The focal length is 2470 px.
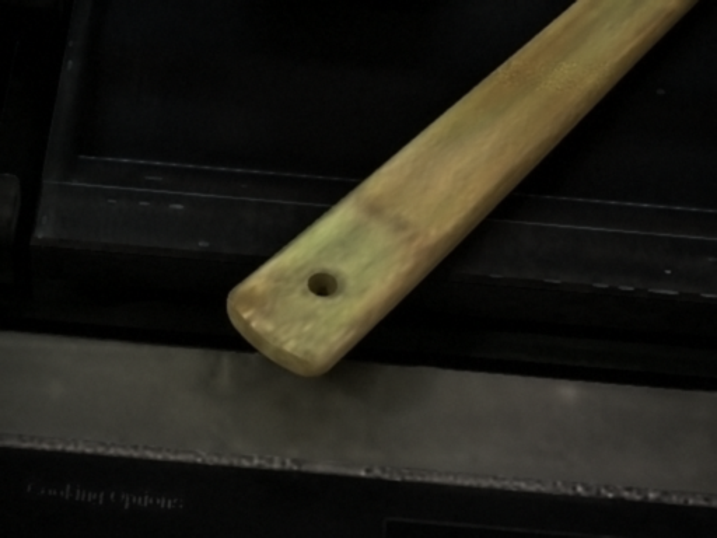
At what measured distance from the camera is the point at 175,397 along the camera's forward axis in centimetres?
53.3

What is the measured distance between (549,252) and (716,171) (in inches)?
2.01

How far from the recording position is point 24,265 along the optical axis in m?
0.55

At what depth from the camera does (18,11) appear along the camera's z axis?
0.57 metres

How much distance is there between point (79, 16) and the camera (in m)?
0.57

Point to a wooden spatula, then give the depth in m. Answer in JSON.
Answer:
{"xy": [457, 189], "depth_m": 0.534}

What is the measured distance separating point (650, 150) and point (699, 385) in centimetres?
5.8

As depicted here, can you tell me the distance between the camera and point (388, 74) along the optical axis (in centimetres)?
56.9

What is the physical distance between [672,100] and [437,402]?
0.09 meters

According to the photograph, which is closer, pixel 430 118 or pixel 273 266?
pixel 273 266

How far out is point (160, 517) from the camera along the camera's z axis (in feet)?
1.72

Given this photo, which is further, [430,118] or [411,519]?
[430,118]

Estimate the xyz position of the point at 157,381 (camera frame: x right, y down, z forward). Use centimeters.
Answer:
(-4.3, 2.4, 53.5)

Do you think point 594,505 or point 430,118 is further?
point 430,118

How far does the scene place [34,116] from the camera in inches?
22.70

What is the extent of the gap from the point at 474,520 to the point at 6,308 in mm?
114

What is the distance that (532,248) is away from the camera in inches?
21.07

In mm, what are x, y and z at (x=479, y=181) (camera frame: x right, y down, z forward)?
(26, -19, 536)
